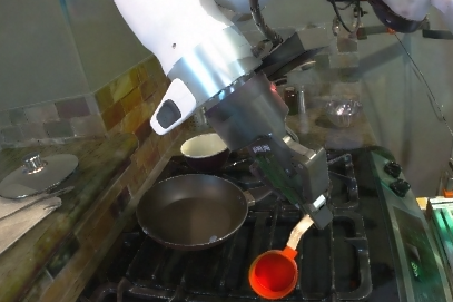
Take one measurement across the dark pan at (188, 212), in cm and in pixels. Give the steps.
True size ≈ 20.1 cm
Opposite edges: (136, 212), (247, 212)
Size in pixels = 247 − 136 = 111 px
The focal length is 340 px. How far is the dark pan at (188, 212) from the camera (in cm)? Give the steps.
Distance = focal length × true size ÷ size in pixels = 340 × 20.1 ÷ 111 = 61.6 cm
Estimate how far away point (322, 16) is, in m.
0.965
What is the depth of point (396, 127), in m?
1.062
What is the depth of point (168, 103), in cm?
33.1
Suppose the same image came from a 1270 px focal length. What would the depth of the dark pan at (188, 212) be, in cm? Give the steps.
Distance = focal length × true size ÷ size in pixels = 1270 × 20.1 ÷ 111 = 230.0 cm
